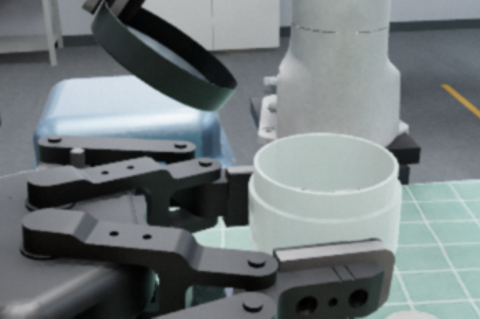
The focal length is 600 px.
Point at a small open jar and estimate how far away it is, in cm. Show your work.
Location: (274, 217)
Edges: (248, 194), (401, 193)
Size in the image = √((401 - 248)² + (194 - 193)²) = 153 px
Actual size ≈ 5.0 cm
Depth = focal length · actual size / size in the image = 600 · 5.0 / 153 = 19.6 cm
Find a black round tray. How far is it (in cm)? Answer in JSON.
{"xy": [173, 78], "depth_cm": 28.3}
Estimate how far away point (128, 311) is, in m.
0.163
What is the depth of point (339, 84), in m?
0.642
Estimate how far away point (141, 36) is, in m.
0.343
